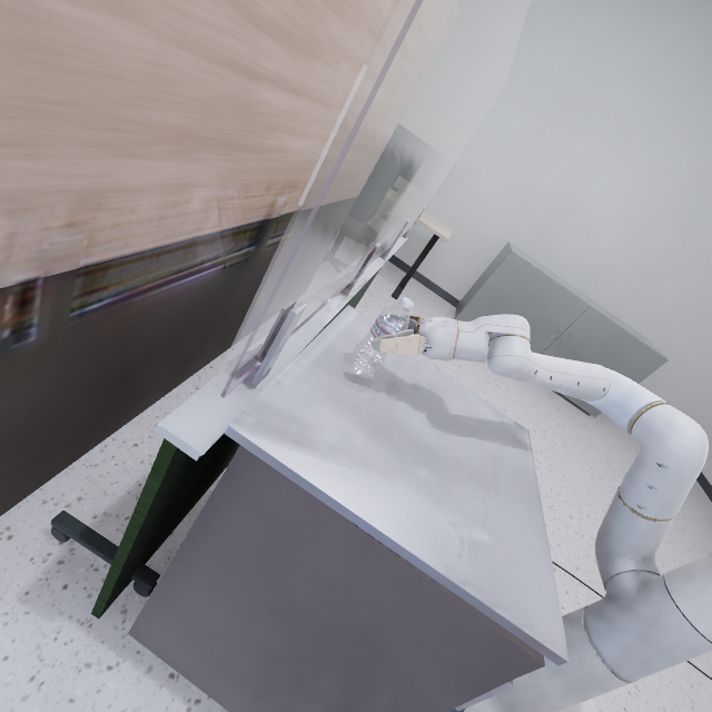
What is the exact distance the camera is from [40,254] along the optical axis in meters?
0.657

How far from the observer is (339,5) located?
0.992 m

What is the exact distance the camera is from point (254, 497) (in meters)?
0.637

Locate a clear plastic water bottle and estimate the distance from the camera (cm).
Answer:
(364, 363), 82.7 cm

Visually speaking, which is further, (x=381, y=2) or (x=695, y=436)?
(x=381, y=2)

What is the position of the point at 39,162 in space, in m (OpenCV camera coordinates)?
(-0.455, -0.278, 0.562)

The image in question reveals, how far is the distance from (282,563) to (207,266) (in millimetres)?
914

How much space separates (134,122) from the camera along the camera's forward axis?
66.2 cm

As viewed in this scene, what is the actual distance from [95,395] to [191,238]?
523mm

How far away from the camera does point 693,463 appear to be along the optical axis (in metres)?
0.763

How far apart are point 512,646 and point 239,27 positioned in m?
1.164

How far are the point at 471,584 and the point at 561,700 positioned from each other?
26.80 inches

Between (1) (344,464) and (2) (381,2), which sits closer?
(1) (344,464)

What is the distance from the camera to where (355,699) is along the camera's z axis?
761 mm

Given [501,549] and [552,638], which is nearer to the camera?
[552,638]

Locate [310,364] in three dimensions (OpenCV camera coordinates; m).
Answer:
(-0.092, 0.017, 0.796)

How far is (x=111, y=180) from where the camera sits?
695 millimetres

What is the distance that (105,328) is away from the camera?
0.952 m
